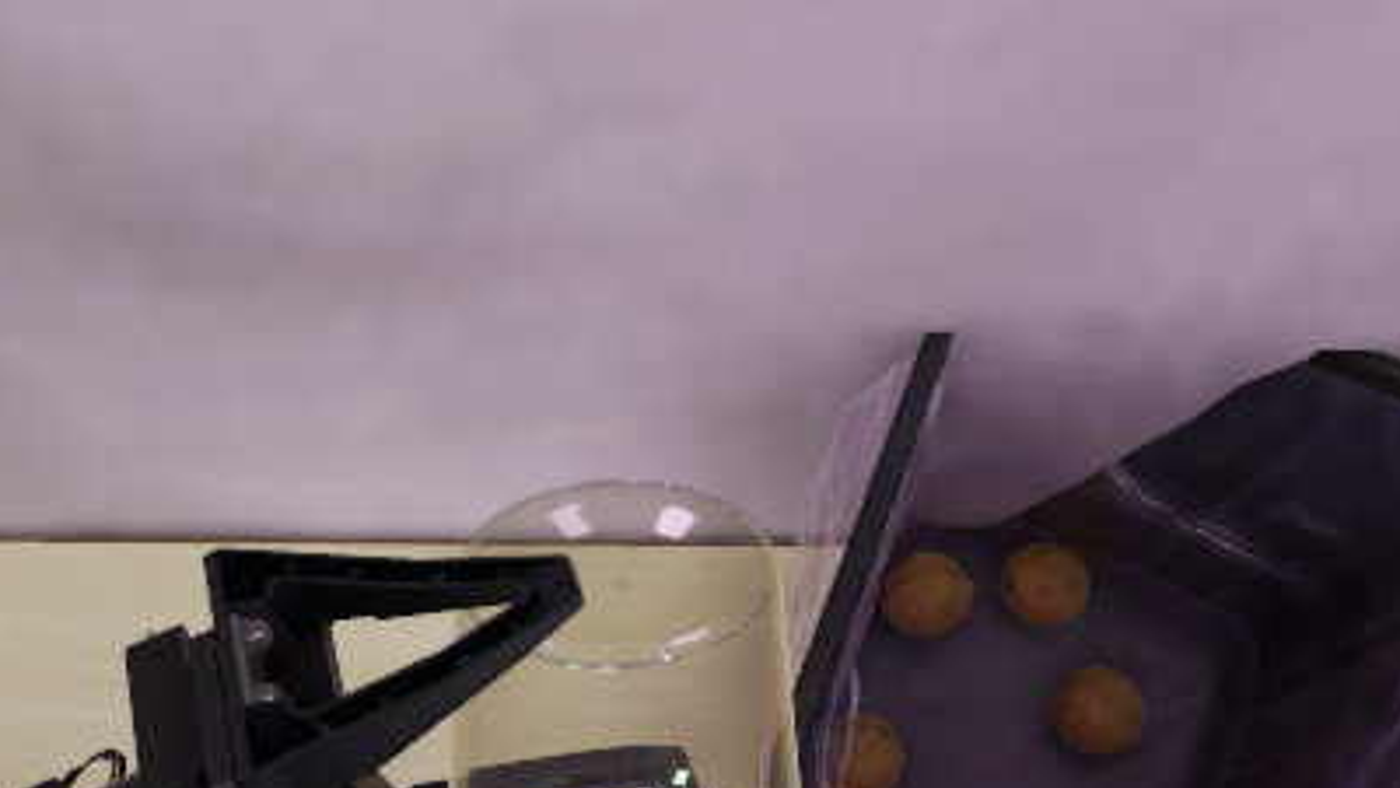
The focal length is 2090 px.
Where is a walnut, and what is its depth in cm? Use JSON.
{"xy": [929, 611], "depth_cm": 85.0}
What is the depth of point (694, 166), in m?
0.497
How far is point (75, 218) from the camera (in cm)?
52.4
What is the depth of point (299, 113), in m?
0.453
